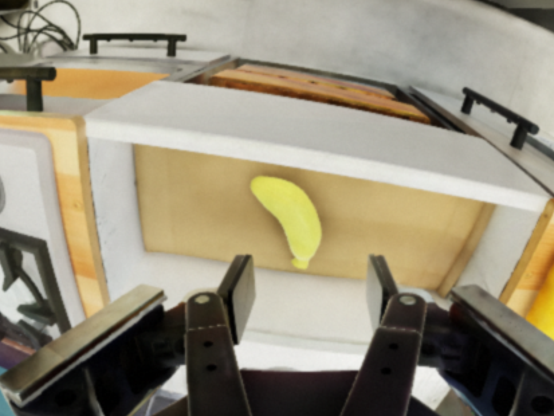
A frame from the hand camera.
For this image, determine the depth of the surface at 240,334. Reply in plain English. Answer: The distance from the camera to the surface at 240,334 is 13 centimeters.
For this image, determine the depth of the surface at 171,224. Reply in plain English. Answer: The distance from the camera to the surface at 171,224 is 34 centimeters.
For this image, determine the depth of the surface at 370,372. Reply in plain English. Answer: The distance from the camera to the surface at 370,372 is 7 centimeters.
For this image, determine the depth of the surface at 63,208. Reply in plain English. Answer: The distance from the camera to the surface at 63,208 is 24 centimeters.
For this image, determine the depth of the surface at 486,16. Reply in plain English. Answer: The distance from the camera to the surface at 486,16 is 61 centimeters.
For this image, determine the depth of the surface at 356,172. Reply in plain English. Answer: The distance from the camera to the surface at 356,172 is 22 centimeters.
